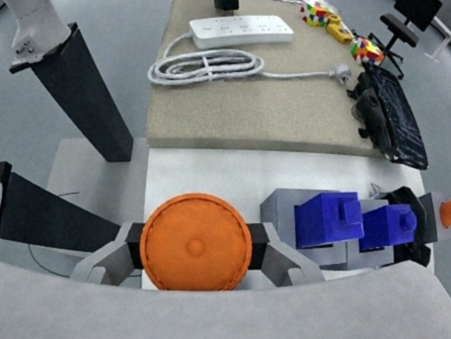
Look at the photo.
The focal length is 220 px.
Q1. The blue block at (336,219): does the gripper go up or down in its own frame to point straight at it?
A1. Down

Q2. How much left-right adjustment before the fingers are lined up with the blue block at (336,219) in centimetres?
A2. 11.6 centimeters right

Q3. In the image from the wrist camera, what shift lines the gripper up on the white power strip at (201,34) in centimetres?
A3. 0.1 centimeters right and 17.3 centimeters up

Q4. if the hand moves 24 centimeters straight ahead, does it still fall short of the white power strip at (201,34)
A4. Yes

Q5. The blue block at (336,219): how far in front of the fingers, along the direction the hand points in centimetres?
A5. 4.3 centimeters

